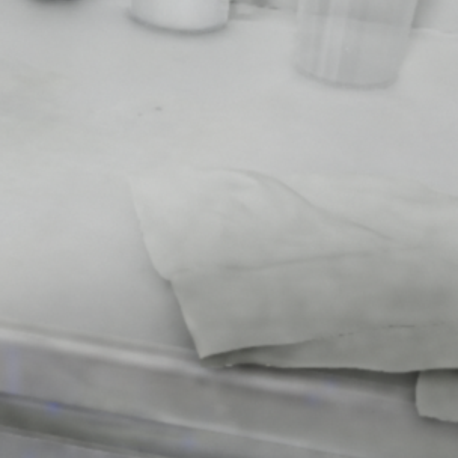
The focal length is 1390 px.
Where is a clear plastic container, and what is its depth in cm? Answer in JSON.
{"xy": [368, 33], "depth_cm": 99.8}
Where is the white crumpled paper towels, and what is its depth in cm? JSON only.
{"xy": [387, 271], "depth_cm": 72.6}
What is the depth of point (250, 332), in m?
0.67
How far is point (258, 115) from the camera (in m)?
0.96
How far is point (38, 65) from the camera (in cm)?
101.1
